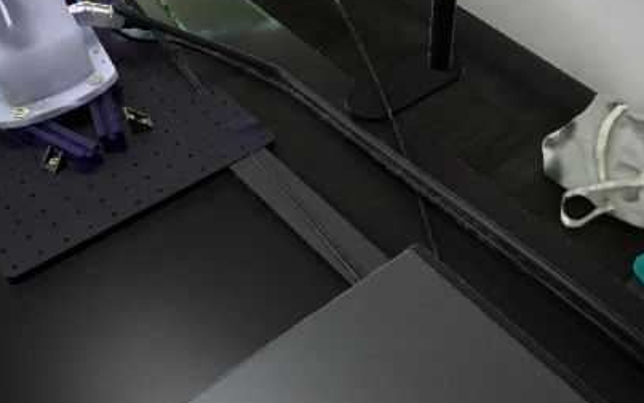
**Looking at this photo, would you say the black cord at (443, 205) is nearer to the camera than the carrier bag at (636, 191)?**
Yes

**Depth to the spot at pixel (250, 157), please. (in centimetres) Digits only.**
84.1

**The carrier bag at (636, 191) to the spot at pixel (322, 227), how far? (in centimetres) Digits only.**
123.6

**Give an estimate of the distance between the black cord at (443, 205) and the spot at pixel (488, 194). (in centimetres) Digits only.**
6.4

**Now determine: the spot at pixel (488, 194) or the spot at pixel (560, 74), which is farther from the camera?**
spot at pixel (560, 74)

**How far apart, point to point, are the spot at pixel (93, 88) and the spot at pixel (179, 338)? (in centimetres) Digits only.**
32.2

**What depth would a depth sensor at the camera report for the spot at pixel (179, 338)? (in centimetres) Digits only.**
69.7

